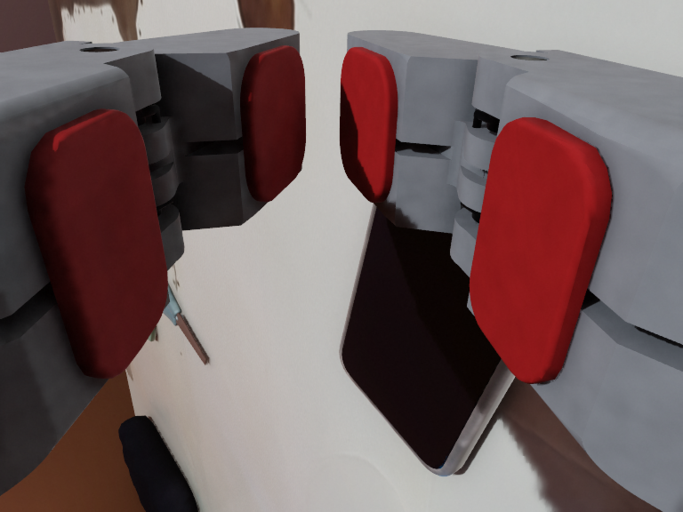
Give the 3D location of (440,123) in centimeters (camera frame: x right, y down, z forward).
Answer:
(1.9, -2.5, 9.4)

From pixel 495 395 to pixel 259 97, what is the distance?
0.417 ft

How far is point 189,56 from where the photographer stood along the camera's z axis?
0.087 meters

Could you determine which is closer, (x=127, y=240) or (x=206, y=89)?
(x=127, y=240)

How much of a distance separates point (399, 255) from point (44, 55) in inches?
5.34

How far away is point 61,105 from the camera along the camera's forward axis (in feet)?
0.171

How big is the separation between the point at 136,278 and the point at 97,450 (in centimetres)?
103.8

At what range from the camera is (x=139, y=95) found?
0.077 metres

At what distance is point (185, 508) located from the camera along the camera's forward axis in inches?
26.66

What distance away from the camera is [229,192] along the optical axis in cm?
10.1

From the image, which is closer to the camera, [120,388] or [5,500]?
[5,500]

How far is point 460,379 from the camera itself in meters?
0.179

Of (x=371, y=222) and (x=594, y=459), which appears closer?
(x=594, y=459)

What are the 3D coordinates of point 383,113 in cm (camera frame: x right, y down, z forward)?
(0.8, -2.8, 9.7)

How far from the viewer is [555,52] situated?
0.087 meters

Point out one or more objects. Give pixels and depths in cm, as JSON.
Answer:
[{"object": "black pouch", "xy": [167, 484], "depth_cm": 68.9}, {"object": "scissors", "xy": [174, 316], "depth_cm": 49.2}]

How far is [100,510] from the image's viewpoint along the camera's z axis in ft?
2.725

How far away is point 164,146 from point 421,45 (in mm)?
55
